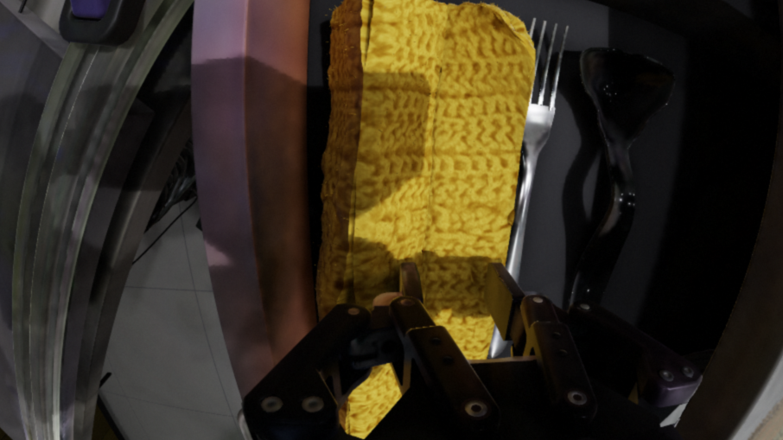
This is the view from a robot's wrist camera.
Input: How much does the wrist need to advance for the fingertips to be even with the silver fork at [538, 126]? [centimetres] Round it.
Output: approx. 3 cm
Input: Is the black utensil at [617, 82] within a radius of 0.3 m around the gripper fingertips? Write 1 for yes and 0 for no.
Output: 1
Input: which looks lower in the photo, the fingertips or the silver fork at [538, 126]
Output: the fingertips
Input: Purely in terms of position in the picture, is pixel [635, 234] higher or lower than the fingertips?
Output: higher
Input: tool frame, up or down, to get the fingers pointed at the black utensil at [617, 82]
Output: up
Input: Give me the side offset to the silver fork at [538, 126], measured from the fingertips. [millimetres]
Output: right: 51 mm
